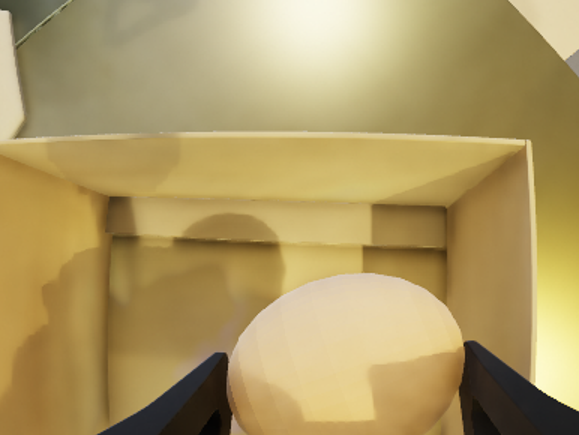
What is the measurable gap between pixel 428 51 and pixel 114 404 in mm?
316

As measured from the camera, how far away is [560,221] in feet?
0.909

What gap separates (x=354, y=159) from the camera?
0.561 feet

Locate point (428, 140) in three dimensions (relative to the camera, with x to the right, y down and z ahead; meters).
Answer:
(0.045, -0.025, 0.144)

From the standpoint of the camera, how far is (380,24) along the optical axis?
0.311m

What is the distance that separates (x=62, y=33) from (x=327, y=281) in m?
0.351

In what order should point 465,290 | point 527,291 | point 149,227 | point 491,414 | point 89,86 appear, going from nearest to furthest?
point 491,414 < point 527,291 < point 465,290 < point 149,227 < point 89,86

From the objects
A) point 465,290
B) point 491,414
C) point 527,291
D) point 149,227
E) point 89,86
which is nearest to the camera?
point 491,414

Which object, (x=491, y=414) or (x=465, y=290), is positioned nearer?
(x=491, y=414)

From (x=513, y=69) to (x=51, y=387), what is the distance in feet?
1.167

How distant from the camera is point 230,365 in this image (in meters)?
0.107

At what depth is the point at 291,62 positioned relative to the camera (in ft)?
1.028

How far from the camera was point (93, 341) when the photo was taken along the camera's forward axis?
25.7cm

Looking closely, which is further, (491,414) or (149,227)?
(149,227)

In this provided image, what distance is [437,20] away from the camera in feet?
1.010

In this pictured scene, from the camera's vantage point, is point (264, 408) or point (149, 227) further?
point (149, 227)

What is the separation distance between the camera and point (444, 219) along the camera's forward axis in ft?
0.809

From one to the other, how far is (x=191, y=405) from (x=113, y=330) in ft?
0.679

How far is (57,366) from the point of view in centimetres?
21.8

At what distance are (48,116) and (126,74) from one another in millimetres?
73

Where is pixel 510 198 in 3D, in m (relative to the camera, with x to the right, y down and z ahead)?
(0.080, -0.007, 0.155)

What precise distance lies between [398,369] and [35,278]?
18.6cm

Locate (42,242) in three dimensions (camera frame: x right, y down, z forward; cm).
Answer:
(-12.4, 1.2, 21.1)
